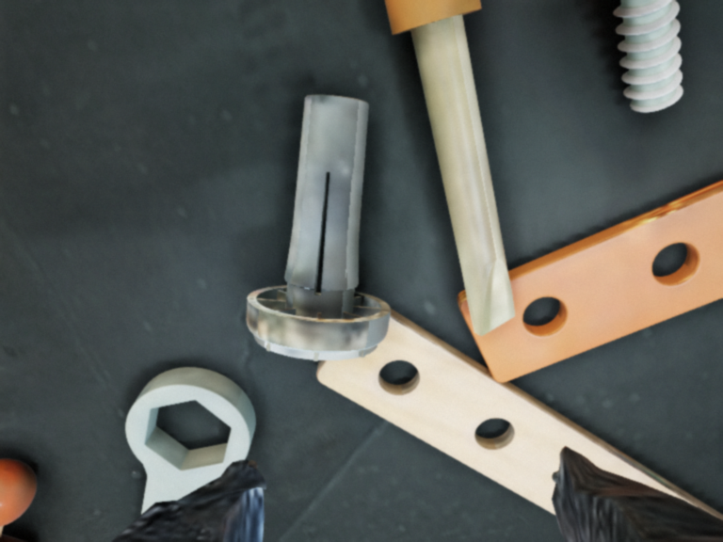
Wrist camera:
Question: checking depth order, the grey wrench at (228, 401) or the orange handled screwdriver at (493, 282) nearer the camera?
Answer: The orange handled screwdriver.

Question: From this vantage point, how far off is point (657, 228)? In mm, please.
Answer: Around 136mm.

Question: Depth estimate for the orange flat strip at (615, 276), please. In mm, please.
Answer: Around 141mm.

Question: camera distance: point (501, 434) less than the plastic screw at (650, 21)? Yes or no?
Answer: No.

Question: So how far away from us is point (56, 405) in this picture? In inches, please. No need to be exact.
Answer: Around 7in.

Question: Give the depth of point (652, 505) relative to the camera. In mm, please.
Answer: Around 63mm.

